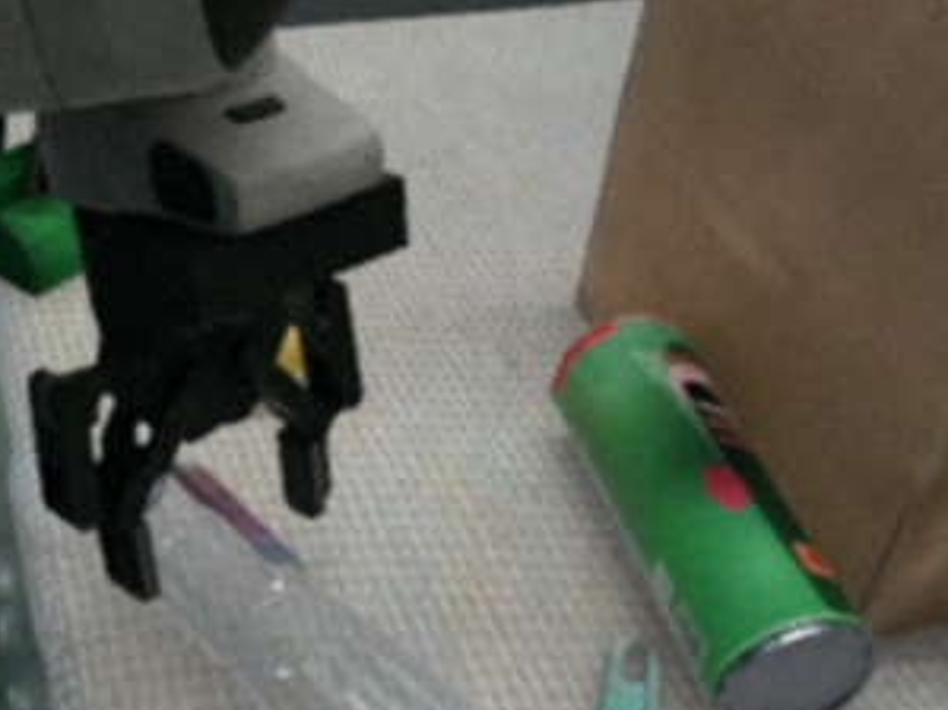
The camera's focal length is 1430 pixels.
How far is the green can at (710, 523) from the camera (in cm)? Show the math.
Physical size: about 6.9 cm
Endpoints: (637, 562), (779, 488)
Size in the image = sqrt((779 - 637)^2 + (562 - 488)^2) = 160 px
Distance = focal length * physical size / size in the image = 1430 * 6.9 / 160 = 61.7 cm
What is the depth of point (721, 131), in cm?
68.3
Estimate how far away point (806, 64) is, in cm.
63.1
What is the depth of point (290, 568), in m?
0.59
